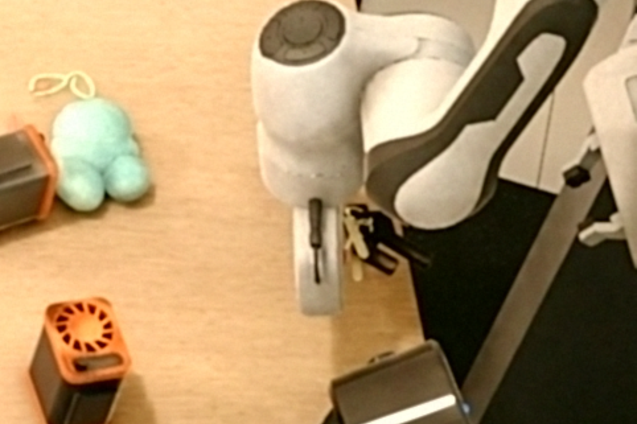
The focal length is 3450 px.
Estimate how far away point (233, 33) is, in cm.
311.1
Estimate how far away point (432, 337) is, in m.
3.883
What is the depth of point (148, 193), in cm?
297.8
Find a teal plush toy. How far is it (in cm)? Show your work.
Pixel: (93, 131)
Opposite edges: (51, 147), (131, 125)
Apparent size = √((131 − 51)² + (147 − 125)²) = 83 px
Real size ≈ 7.4 cm
Depth = focal length × real size / apparent size = 3450 × 7.4 / 83 = 307.6 cm
